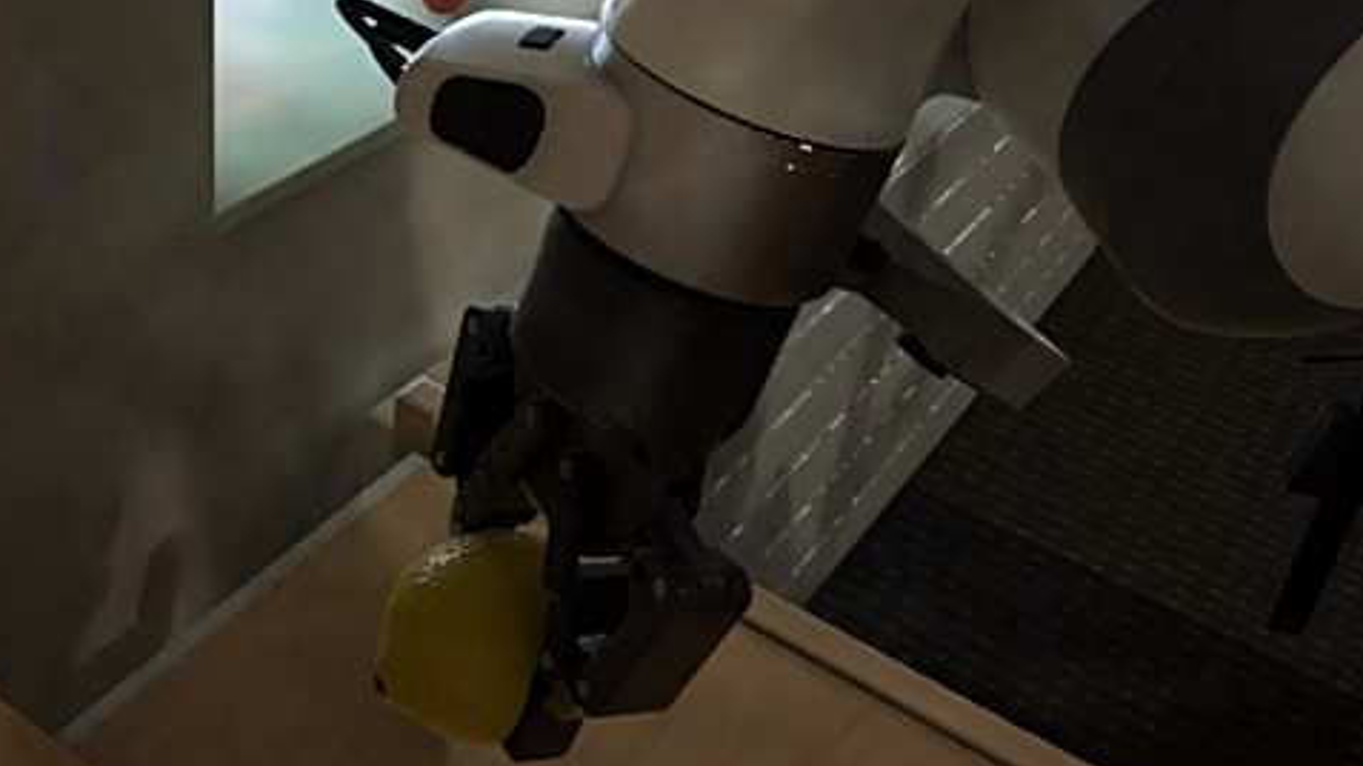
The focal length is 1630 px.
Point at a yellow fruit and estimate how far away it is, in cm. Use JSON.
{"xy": [481, 584], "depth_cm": 49.9}
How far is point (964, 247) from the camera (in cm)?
139.4
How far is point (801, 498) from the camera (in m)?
1.257
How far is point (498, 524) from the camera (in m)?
0.533
